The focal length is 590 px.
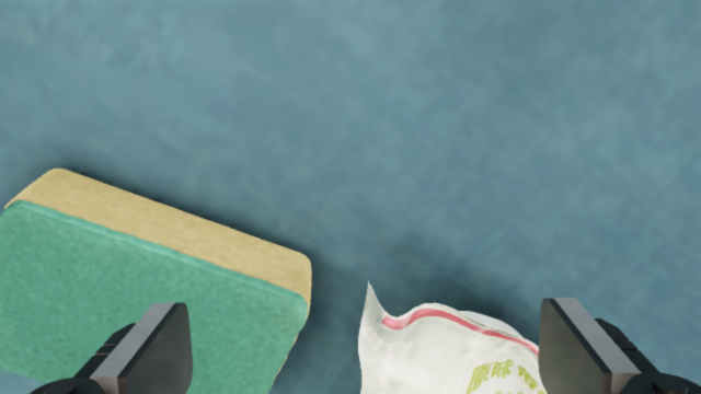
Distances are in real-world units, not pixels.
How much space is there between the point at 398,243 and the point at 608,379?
0.125 m

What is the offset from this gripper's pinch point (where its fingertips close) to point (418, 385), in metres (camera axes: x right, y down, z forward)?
(0.020, 0.032, 0.054)

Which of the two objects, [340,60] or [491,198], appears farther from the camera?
[491,198]

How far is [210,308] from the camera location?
7.72 inches

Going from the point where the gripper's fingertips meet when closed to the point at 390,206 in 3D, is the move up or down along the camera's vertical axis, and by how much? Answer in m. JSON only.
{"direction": "up", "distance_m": 0.029}

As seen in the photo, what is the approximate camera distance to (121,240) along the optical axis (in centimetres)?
18.6

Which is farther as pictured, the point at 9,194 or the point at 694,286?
the point at 694,286

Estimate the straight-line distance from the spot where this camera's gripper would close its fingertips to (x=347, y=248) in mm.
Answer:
77

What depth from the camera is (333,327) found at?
0.787 feet

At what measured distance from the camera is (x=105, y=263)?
188 millimetres

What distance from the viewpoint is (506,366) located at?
21.5 cm

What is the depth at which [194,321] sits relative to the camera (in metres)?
0.198

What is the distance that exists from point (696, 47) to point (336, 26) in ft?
0.398

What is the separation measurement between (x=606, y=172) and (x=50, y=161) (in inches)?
7.86

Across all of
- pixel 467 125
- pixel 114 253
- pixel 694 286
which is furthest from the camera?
pixel 694 286

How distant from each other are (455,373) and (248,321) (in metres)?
0.074

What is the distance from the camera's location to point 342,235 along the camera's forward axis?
0.223 m

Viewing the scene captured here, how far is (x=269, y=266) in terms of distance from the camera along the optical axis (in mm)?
206

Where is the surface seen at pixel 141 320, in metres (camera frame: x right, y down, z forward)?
(-0.046, 0.027, 0.130)

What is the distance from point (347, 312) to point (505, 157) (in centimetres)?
8.7

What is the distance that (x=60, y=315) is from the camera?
7.69 inches

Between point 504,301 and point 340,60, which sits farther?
point 504,301

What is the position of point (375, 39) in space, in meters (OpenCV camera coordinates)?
(0.008, -0.052, 0.195)

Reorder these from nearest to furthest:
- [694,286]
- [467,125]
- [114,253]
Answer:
[114,253] → [467,125] → [694,286]

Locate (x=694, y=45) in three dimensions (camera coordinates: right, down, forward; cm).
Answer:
(11.6, -5.1, 19.9)

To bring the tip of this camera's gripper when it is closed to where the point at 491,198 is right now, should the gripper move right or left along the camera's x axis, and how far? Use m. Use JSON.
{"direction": "right", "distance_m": 0.049}

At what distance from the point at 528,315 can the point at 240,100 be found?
0.142 m
